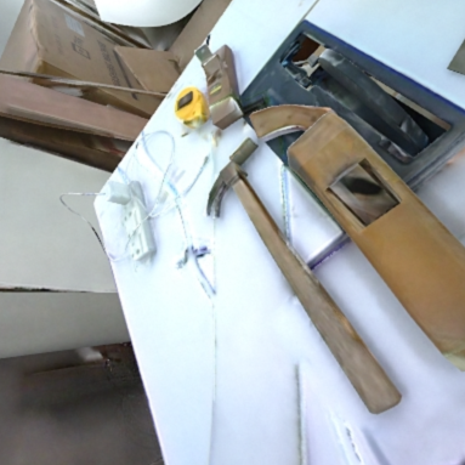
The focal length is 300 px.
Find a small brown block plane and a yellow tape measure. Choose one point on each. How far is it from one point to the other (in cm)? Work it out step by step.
Small brown block plane: pixel (224, 64), depth ~ 44.4 cm
Yellow tape measure: pixel (191, 115), depth ~ 47.1 cm
Difference across the image ~ 8.3 cm
Depth difference = 47.1 - 44.4 = 2.7 cm
Distance = sqrt(difference across the image**2 + depth difference**2) = sqrt(8.3**2 + 2.7**2) = 8.7 cm
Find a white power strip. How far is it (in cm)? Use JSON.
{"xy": [145, 245], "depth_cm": 50.0}
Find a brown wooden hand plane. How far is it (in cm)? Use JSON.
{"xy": [406, 243], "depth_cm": 22.7}
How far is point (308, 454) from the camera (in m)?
0.290
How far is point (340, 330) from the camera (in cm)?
27.2
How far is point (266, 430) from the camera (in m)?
0.322
